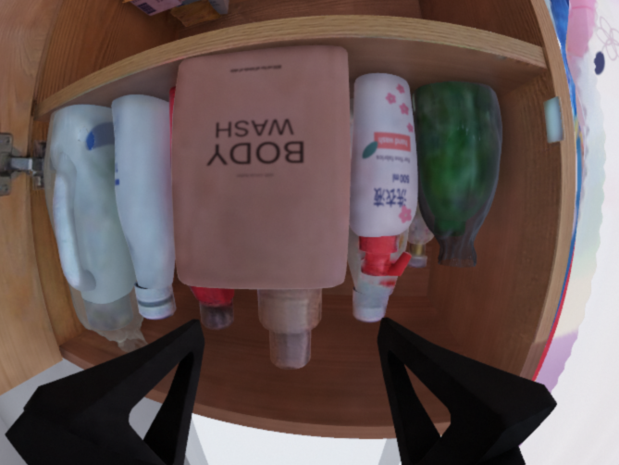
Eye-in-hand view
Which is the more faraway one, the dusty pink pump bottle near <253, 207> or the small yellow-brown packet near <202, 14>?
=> The farther one is the small yellow-brown packet.
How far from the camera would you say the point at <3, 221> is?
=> Somewhere near 14.6cm.
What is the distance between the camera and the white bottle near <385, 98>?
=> 18.0cm from the camera.
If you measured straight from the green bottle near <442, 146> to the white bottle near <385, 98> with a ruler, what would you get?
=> About 5.7cm, straight-line.
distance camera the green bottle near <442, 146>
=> Roughly 18.6cm from the viewpoint.
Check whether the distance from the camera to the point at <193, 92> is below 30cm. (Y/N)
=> Y.
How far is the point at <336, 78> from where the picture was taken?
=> I'd say 14.3cm.
